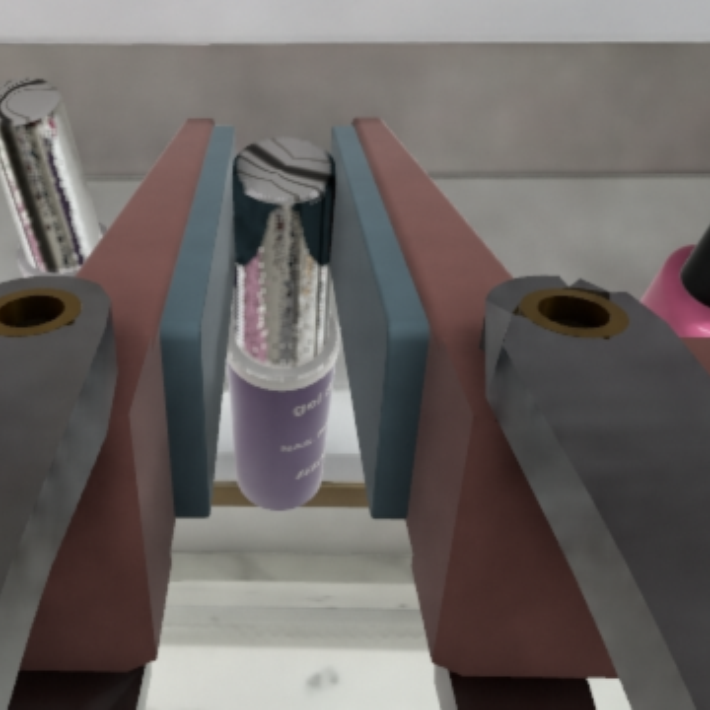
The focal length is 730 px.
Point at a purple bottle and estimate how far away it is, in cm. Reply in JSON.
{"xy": [286, 462], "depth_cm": 14.2}
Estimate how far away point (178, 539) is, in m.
0.493
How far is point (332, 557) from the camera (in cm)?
50.5
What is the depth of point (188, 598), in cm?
52.8
